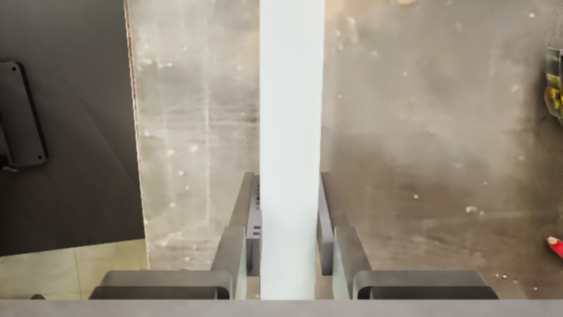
Operator: Question for the scene: gripper goes 20 centimetres ahead in its facing direction — is the red pencil at <558, 244> still beyond it? Reply YES or NO.
Robot: NO.
Operator: left or right of the jaws: the red pencil at <558, 244>
Robot: right
Operator: The red pencil at <558, 244> relative to the end effector axis, up/down, as seen from the wrist camera? No need to be exact.
Robot: Estimate: 8 centimetres down.
